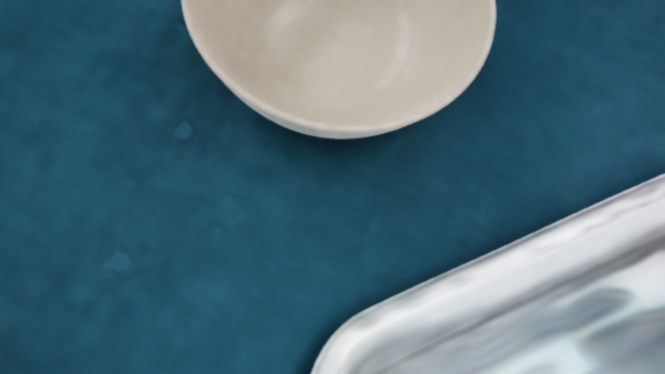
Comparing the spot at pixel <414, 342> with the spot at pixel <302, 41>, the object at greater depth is the spot at pixel <302, 41>.
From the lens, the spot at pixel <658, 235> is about 31.1cm away.
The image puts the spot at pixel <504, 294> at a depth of 28.6cm.
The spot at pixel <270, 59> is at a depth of 31.3cm.
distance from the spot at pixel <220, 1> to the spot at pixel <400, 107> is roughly 8.4cm
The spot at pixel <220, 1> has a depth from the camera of 30.0cm.
